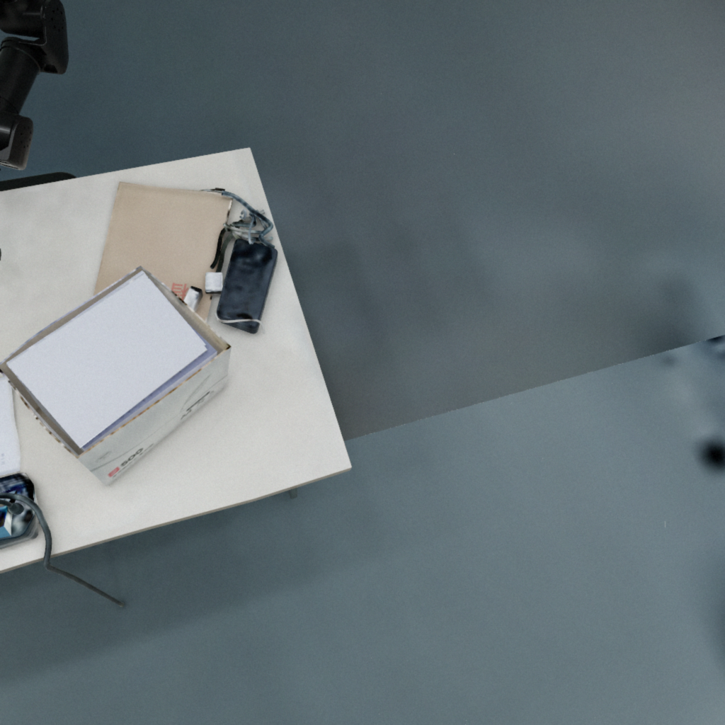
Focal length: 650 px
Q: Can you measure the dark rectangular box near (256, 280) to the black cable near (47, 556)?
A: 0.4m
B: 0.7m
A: B: 0.7m
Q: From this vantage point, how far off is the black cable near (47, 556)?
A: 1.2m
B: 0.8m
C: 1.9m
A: A: 1.2m
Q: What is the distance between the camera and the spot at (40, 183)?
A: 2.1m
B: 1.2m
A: A: 2.1m
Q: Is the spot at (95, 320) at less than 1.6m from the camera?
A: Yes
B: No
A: A: Yes
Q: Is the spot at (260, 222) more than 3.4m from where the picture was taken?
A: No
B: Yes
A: A: No
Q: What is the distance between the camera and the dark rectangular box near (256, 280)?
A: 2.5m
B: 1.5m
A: B: 1.5m
